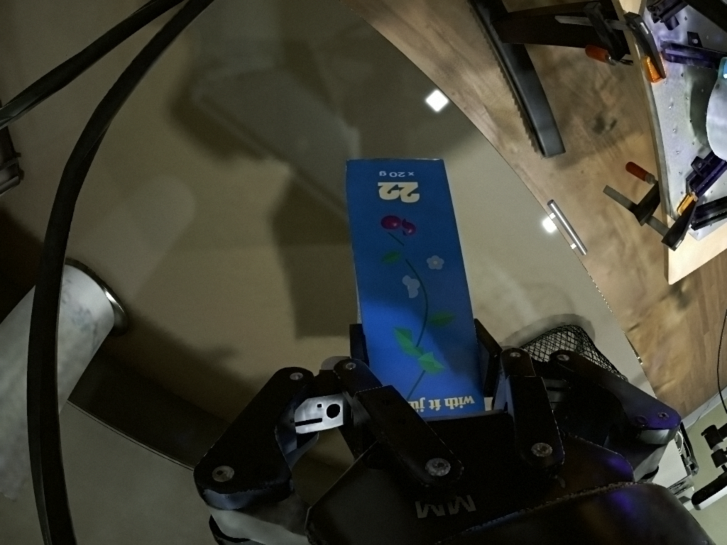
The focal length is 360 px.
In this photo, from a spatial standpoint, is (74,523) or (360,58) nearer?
(360,58)

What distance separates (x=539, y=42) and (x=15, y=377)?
1.110m

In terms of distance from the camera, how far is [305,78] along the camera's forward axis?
0.272 metres

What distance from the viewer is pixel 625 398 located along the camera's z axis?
0.285ft

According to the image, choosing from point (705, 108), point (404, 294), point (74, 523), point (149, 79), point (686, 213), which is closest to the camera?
point (404, 294)

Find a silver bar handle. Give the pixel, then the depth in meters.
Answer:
(552, 203), 0.462 meters

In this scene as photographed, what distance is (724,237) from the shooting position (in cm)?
47.0

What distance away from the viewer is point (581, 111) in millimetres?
1074

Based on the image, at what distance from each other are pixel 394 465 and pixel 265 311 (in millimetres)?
372

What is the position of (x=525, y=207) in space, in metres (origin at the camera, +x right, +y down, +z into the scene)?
(0.168, -0.067, 0.340)

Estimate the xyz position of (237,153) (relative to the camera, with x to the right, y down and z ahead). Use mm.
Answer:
(-119, -112, 311)

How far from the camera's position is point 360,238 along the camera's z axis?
173 millimetres

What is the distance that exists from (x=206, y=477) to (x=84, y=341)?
41.8cm

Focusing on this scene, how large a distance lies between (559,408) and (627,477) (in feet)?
0.188

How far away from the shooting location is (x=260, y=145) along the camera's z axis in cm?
30.7

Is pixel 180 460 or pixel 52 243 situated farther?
pixel 180 460

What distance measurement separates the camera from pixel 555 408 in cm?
11.7

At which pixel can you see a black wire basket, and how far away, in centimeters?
(532, 341), 44.4 centimeters

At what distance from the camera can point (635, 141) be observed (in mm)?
1114
